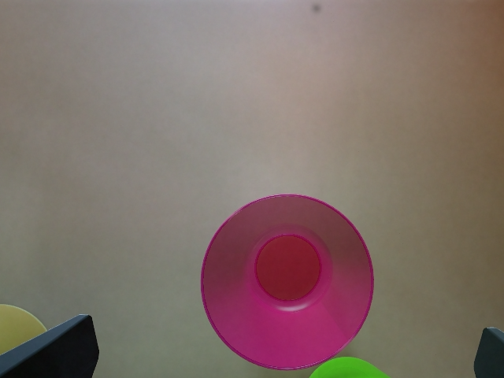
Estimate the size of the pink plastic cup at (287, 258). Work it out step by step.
Physical size ≈ 8.0 cm
Edge pixels: (287, 193), (287, 370)
Apparent size = 370 - 193 = 177 px
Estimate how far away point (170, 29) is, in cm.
28.7
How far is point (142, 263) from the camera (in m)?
0.267
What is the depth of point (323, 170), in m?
0.276
